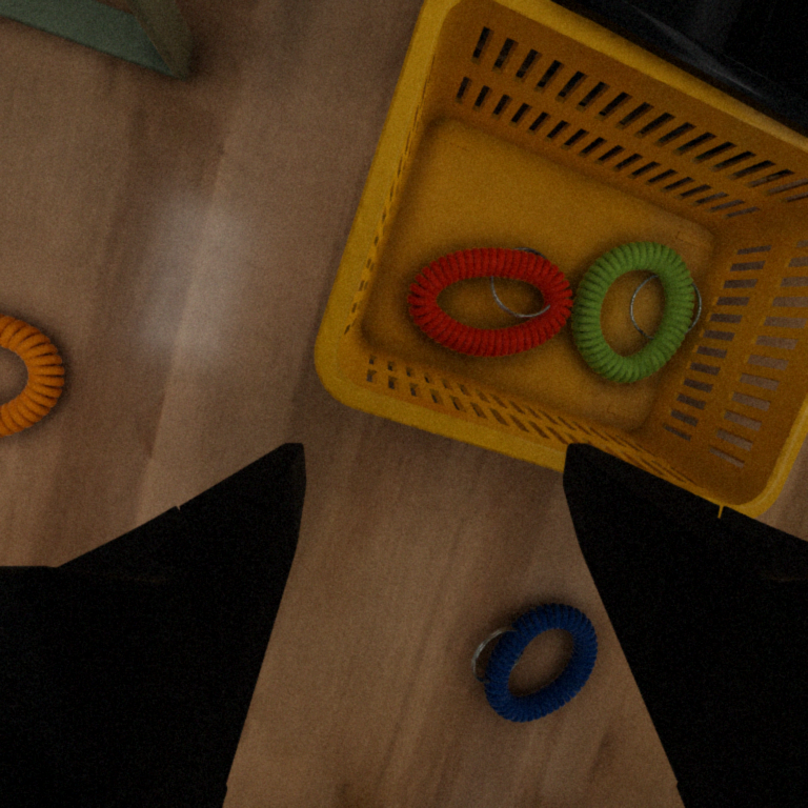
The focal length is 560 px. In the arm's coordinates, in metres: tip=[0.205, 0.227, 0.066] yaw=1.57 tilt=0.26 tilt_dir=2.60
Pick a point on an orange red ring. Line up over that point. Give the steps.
Orange red ring: pixel (504, 260)
Where the gripper would land: (405, 424)
Gap right in the image ≈ 0.045 m
Gap up in the image ≈ 0.048 m
Image right, in the arm's axes = (cos(yaw), sin(yaw)) = (cos(1.57), sin(1.57)) = (0.001, 1.000)
Image up, in the arm's axes = (-sin(yaw), cos(yaw)) = (-1.000, 0.001)
Move = gap right × image right + gap up × image up = 0.045 × (0.001, 1.000) + 0.048 × (-1.000, 0.001) = (-0.048, 0.045) m
New position = tip + move = (0.205, 0.227) + (-0.048, 0.045) = (0.157, 0.272) m
Distance to move = √((-0.048)² + 0.045²) = 0.066 m
Lined up before moving (within 0.02 m)? 0.066 ≥ 0.02, so no
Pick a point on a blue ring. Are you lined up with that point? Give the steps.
Blue ring: pixel (512, 710)
Where the gripper would land: (405, 424)
Gap right in the image ≈ 0.055 m
Gap up in the image ≈ -0.138 m
Image right, in the arm's axes = (cos(yaw), sin(yaw)) = (cos(1.57), sin(1.57)) = (0.001, 1.000)
Image up, in the arm's axes = (-sin(yaw), cos(yaw)) = (-1.000, 0.001)
Move = gap right × image right + gap up × image up = 0.055 × (0.001, 1.000) + (-0.138) × (-1.000, 0.001) = (0.138, 0.055) m
New position = tip + move = (0.205, 0.227) + (0.138, 0.055) = (0.343, 0.282) m
Distance to move = √(0.138² + 0.055²) = 0.149 m
Lined up (within 0.02 m)? 0.149 ≥ 0.02, so no
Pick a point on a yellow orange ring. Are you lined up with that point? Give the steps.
Yellow orange ring: pixel (18, 340)
Where the gripper would land: (405, 424)
Gap right in the image ≈ -0.121 m
Gap up in the image ≈ 0.020 m
Image right, in the arm's axes = (cos(yaw), sin(yaw)) = (cos(1.57), sin(1.57)) = (0.001, 1.000)
Image up, in the arm's axes = (-sin(yaw), cos(yaw)) = (-1.000, 0.001)
Move = gap right × image right + gap up × image up = -0.121 × (0.001, 1.000) + 0.020 × (-1.000, 0.001) = (-0.020, -0.121) m
New position = tip + move = (0.205, 0.227) + (-0.020, -0.121) = (0.185, 0.106) m
Distance to move = √((-0.020)² + (-0.121)²) = 0.123 m
Lined up (within 0.02 m)? 0.123 ≥ 0.02, so no
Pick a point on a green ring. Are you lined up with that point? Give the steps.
Green ring: pixel (668, 346)
Where the gripper would land: (405, 424)
Gap right in the image ≈ 0.109 m
Gap up in the image ≈ 0.017 m
Image right, in the arm's axes = (cos(yaw), sin(yaw)) = (cos(1.57), sin(1.57)) = (0.001, 1.000)
Image up, in the arm's axes = (-sin(yaw), cos(yaw)) = (-1.000, 0.001)
Move = gap right × image right + gap up × image up = 0.109 × (0.001, 1.000) + 0.017 × (-1.000, 0.001) = (-0.017, 0.109) m
New position = tip + move = (0.205, 0.227) + (-0.017, 0.109) = (0.188, 0.336) m
Distance to move = √((-0.017)² + 0.109²) = 0.110 m
Lined up (within 0.02 m)? 0.110 ≥ 0.02, so no
